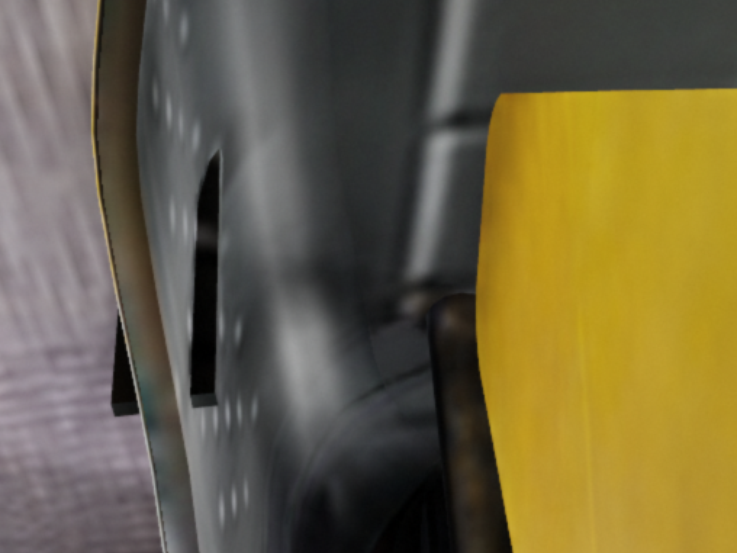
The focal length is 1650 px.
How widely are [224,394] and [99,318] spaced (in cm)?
2.3

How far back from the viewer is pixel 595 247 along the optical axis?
0.209ft

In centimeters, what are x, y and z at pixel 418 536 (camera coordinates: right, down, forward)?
(0.4, 2.1, 13.8)

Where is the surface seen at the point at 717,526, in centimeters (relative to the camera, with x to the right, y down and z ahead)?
(1.0, 0.7, 5.1)

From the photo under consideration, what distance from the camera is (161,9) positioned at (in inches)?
3.33

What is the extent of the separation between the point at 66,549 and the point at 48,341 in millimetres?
29

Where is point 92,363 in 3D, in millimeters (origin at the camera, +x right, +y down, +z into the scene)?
(-21, 7, 128)

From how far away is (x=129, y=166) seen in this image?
0.239ft

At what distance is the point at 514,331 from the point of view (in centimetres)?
8.0

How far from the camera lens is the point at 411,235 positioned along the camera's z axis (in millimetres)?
116

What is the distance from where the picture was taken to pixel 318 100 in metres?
0.105

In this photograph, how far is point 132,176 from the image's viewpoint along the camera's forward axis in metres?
0.073

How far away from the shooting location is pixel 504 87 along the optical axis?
106mm

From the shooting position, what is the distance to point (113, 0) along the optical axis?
0.219 ft
